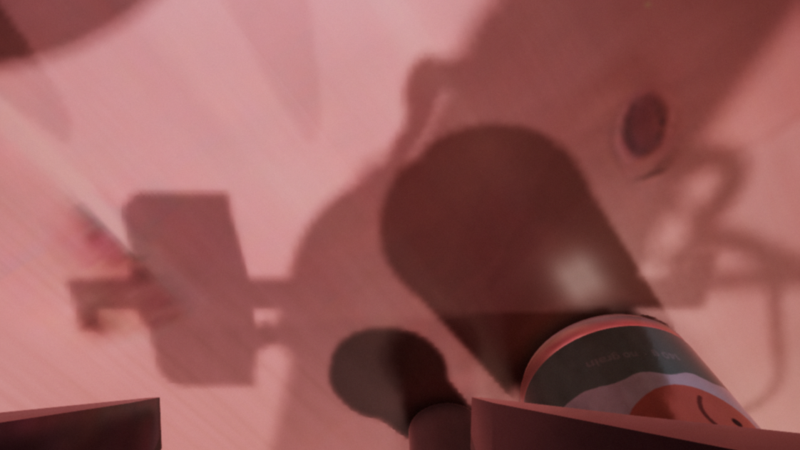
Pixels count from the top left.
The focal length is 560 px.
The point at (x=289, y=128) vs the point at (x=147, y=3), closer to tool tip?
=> The point at (x=289, y=128).
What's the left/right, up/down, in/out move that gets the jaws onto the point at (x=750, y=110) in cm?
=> Right: 10.7 centimeters, up: 6.0 centimeters and forward: 4.1 centimeters.
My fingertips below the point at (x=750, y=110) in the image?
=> Yes.
